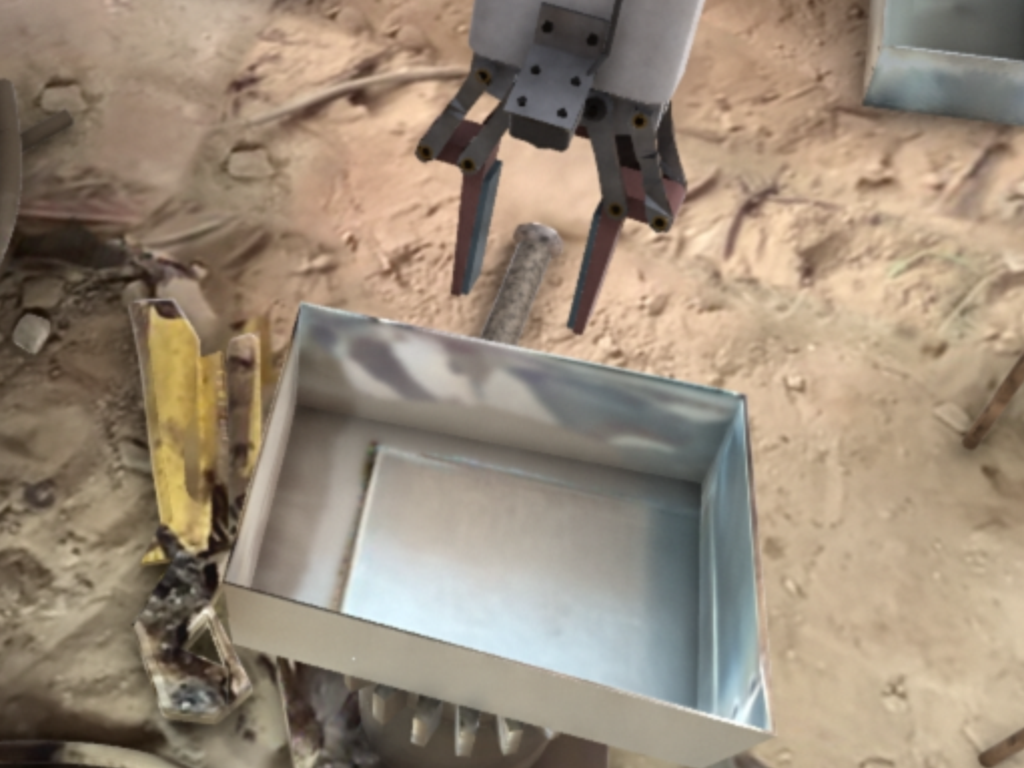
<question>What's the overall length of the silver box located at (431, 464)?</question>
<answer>Somewhere around 7.1 inches.</answer>
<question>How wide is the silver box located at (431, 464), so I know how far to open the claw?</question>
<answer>Maybe 4.9 inches.</answer>
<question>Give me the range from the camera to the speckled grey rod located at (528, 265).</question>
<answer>Its depth is about 35.6 inches.</answer>
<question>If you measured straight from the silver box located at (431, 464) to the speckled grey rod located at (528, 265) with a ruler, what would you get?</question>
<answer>My estimate is 9.5 inches.</answer>
